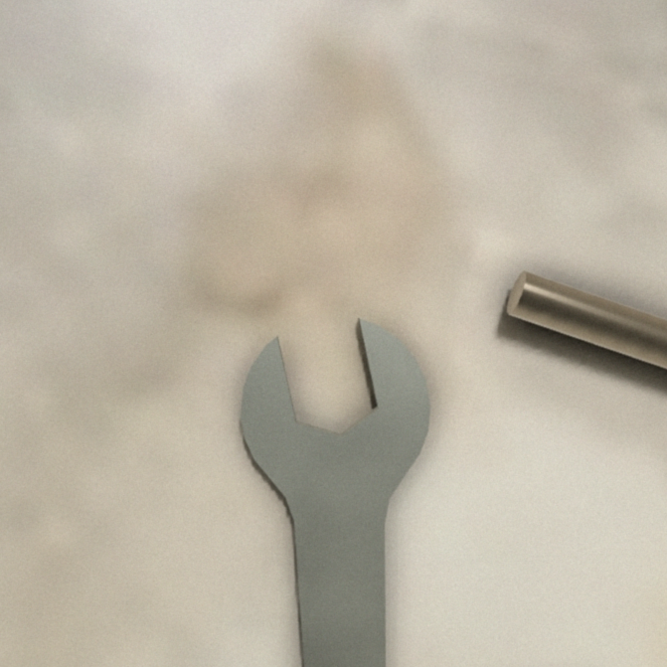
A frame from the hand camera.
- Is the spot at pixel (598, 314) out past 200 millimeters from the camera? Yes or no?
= No
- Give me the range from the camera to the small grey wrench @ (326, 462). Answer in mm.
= 103
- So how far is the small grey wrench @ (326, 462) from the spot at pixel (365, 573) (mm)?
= 15
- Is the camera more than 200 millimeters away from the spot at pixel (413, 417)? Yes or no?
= No
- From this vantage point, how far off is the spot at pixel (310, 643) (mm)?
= 104
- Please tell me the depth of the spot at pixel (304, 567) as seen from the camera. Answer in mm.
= 104
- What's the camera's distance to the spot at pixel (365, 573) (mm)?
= 104
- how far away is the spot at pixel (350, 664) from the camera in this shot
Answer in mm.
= 104
